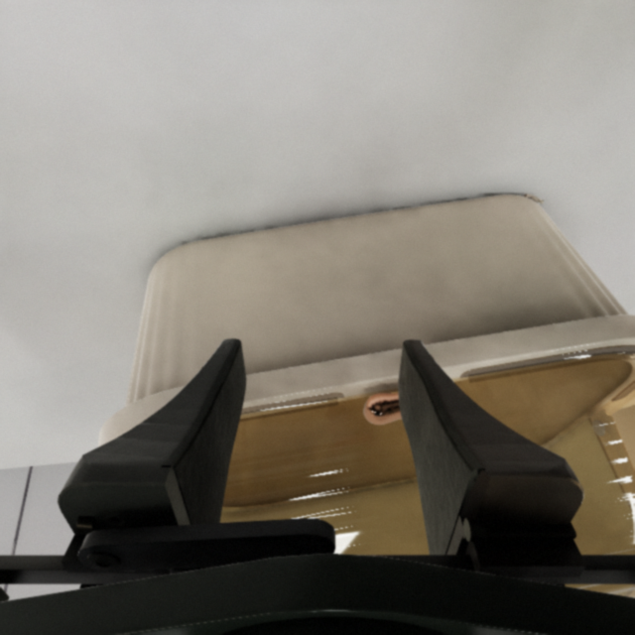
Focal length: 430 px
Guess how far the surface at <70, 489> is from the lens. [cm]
8.6cm.

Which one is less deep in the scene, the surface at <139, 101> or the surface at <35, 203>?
The surface at <139, 101>.

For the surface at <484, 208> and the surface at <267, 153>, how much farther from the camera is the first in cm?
4.1cm.

